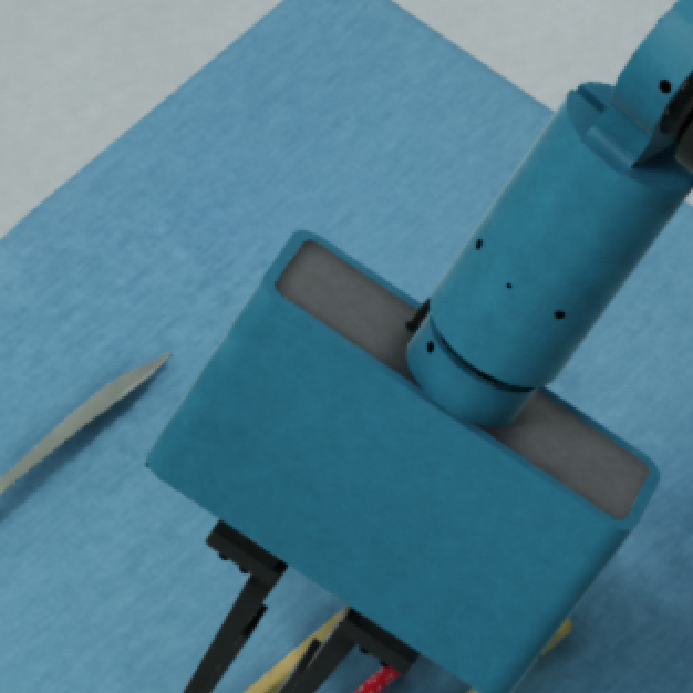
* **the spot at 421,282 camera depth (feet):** 5.9
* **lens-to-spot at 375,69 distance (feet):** 6.1
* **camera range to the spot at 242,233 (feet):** 6.0
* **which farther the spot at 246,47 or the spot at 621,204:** spot at 246,47
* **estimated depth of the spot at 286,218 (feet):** 6.0
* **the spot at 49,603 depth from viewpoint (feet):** 5.7
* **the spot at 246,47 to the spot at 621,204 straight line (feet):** 1.4
